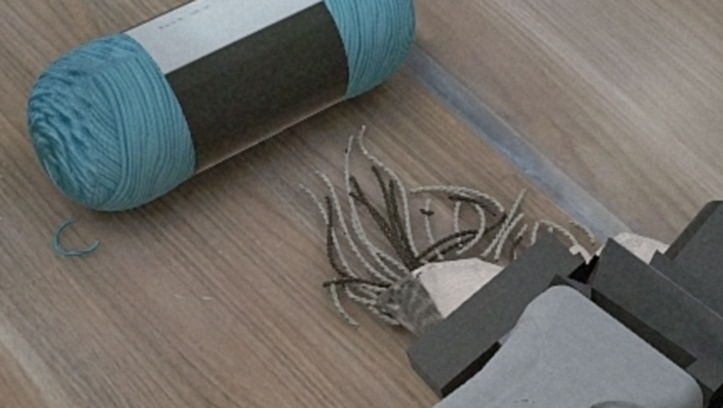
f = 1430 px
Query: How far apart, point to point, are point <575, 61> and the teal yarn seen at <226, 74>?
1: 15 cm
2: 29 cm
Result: 2
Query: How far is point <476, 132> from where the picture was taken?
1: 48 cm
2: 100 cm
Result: 2
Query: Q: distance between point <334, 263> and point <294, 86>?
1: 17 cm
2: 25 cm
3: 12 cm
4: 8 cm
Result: 3
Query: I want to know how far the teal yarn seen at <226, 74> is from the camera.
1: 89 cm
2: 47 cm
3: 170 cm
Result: 1
